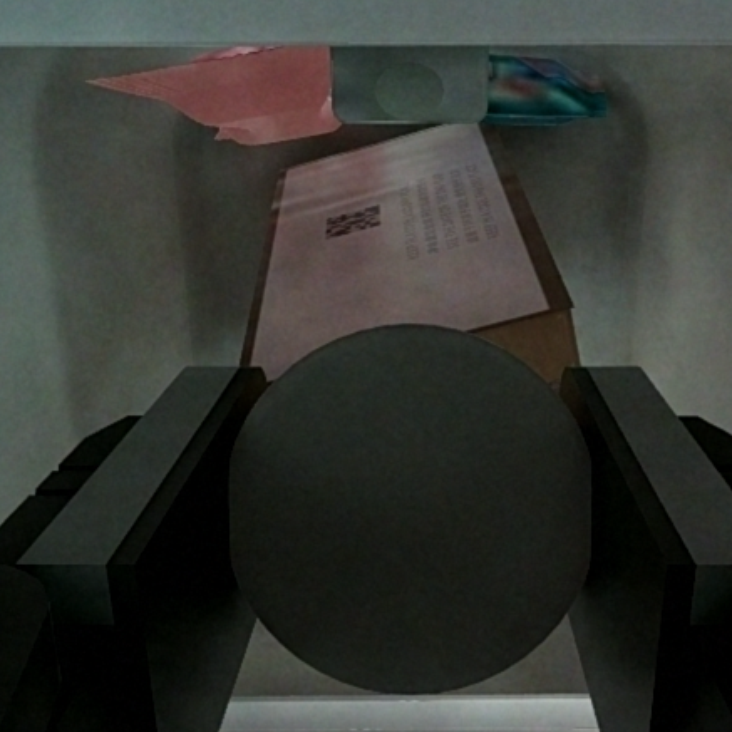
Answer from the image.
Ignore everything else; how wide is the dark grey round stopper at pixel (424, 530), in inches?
1.1in
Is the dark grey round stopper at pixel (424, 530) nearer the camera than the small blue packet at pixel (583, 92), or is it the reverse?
the dark grey round stopper
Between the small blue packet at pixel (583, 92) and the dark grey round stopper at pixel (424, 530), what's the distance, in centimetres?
18.3cm
